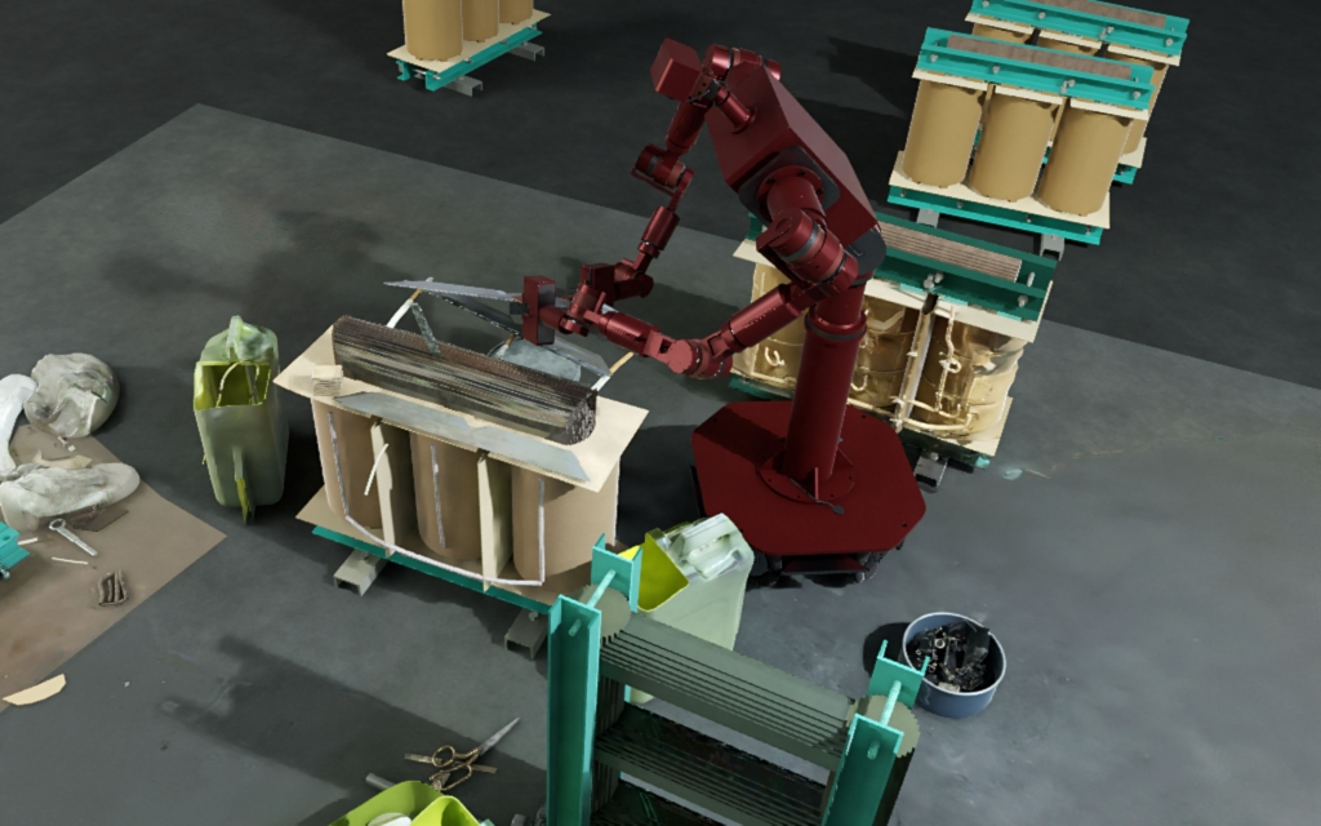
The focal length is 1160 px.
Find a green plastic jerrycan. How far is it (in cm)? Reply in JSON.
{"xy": [226, 420], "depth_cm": 287.4}
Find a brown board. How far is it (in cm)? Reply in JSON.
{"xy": [40, 621], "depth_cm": 276.1}
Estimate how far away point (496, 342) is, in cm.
371.2
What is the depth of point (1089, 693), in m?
2.81
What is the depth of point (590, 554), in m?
2.67
